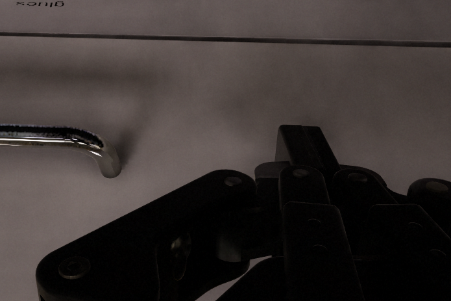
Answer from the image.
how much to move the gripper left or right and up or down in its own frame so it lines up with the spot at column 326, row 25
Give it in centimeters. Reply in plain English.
The sideways and vertical offset from the gripper's axis to the spot at column 326, row 25 is 2.4 centimeters right and 3.4 centimeters up.
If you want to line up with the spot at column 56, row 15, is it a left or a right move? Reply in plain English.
The spot at column 56, row 15 lies to the gripper's left.
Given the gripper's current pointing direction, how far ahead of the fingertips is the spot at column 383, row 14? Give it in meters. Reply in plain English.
The remaining forward travel before the fingers are even with the spot at column 383, row 14 is 0.082 meters.
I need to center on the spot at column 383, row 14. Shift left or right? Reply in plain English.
Relative to my fingers, the spot at column 383, row 14 is on my right.
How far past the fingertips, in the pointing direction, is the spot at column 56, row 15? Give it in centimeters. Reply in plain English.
Projected onto the approach axis, the distance from the fingertips to the spot at column 56, row 15 comes to 8.0 centimeters.
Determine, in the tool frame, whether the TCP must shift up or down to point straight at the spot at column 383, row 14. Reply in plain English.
To aim directly at the spot at column 383, row 14, the end effector must shift, in its own frame, up.
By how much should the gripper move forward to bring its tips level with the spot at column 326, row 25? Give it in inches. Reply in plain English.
Measured along the approach axis, the fingertips are short of the spot at column 326, row 25 by 3.0 inches.
